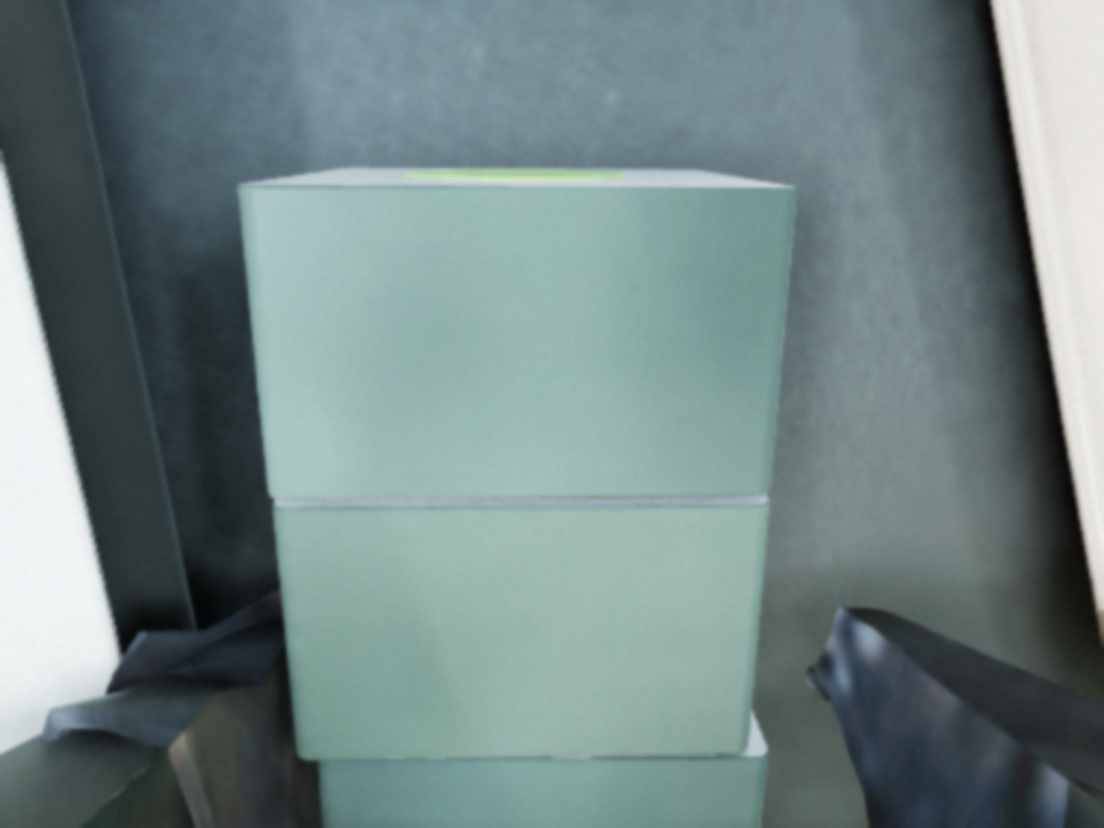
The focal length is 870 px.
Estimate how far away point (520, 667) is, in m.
0.066
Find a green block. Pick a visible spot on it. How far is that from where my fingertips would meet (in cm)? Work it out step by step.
Where the fingertips would meet: pixel (578, 653), depth ≈ 8.7 cm
Green block: pixel (395, 635), depth ≈ 6.5 cm
Forward = object depth - fingertip depth = 6.5 - 8.7 = -2.2 cm
Right of the fingertips ≈ -1.4 cm
Down from the fingertips ≈ -0.7 cm
Total distance = sqrt(forward^2 + right^2 + down^2) = sqrt((-2.2)^2 + (-1.4)^2 + (-0.7)^2) = 2.7 cm
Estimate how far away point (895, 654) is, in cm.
7.2
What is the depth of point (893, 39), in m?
0.088
